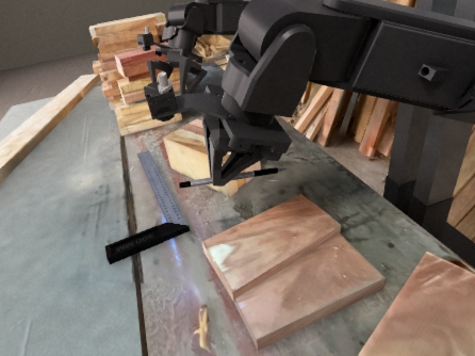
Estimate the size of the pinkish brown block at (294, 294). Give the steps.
Physical size ≈ 17.9 cm
Edges: (243, 320), (366, 259)
Apparent size = √((366 - 243)² + (320 - 259)²) = 137 px
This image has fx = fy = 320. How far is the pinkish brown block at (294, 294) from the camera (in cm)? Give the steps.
Depth = focal length · physical size / apparent size = 320 · 17.9 / 137 = 41.8 cm
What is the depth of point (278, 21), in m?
0.255
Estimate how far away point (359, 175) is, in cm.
188.3
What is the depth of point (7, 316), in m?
0.461
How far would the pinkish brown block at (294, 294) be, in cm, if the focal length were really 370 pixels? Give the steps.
Depth = focal length · physical size / apparent size = 370 · 17.9 / 137 = 48.3 cm
